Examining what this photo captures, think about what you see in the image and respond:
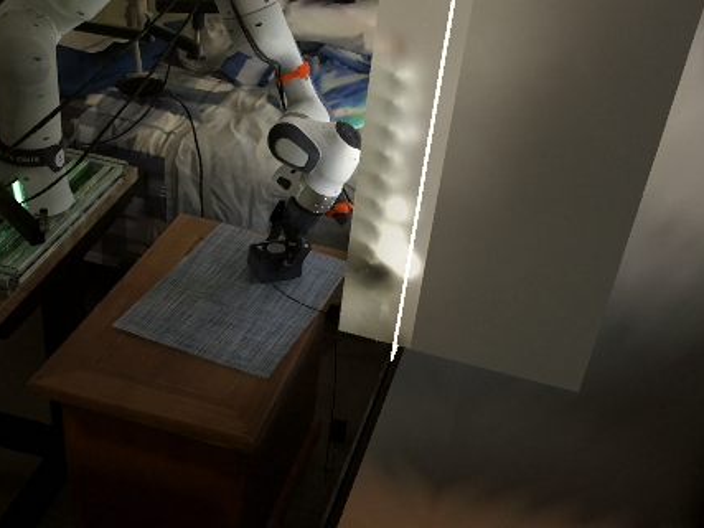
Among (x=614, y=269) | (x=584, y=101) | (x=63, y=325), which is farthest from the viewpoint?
(x=63, y=325)

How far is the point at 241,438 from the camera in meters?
1.522

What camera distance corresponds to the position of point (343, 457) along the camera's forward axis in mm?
2351

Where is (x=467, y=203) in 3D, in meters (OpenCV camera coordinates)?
(0.184, -0.096, 1.418)

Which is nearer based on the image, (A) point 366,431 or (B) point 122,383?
(B) point 122,383

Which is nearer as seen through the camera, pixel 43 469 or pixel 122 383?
pixel 122 383

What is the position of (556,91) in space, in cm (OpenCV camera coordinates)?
(29.7, -25.0, 128.6)

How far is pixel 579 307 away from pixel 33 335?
175.9 centimetres

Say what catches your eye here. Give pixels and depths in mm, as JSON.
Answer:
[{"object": "gray woven placemat", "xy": [205, 291], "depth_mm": 1860}, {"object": "black alarm clock", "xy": [264, 261], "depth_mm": 1867}]

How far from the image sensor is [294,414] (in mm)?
2018

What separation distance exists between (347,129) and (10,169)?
2.107ft

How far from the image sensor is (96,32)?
6.333 feet

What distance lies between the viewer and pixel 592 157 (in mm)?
1322

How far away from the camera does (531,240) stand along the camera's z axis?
1419 millimetres

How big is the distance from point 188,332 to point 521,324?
65.0cm

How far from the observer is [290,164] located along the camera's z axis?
1.728 meters

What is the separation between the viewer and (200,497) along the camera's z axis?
167.9 cm

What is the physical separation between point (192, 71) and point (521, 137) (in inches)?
69.48
